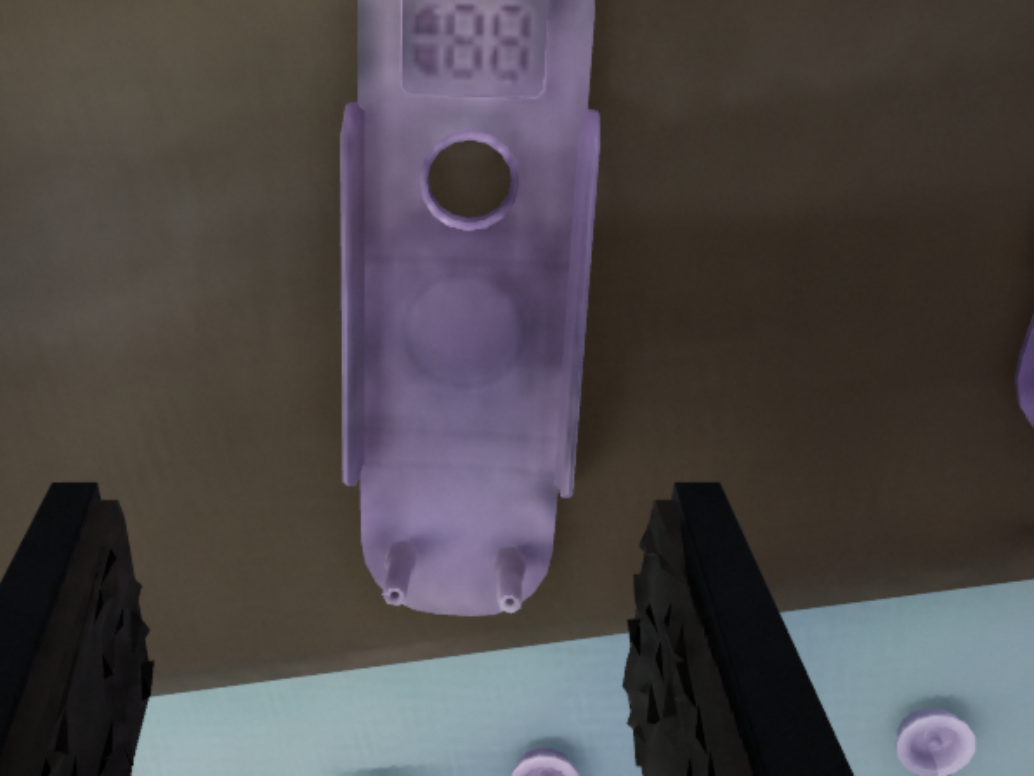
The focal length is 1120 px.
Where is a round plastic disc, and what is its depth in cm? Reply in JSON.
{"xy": [925, 729], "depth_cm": 17.3}
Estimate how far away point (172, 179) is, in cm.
14.7
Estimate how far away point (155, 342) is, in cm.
15.5
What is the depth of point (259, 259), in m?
0.150
